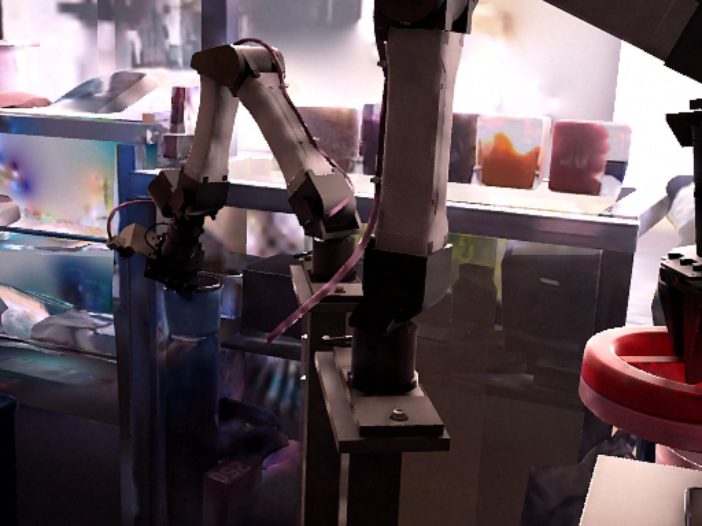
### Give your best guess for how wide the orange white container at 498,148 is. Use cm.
The real-world width of the orange white container at 498,148 is close to 14 centimetres.

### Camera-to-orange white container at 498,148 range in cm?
The distance from the camera to the orange white container at 498,148 is 156 centimetres.

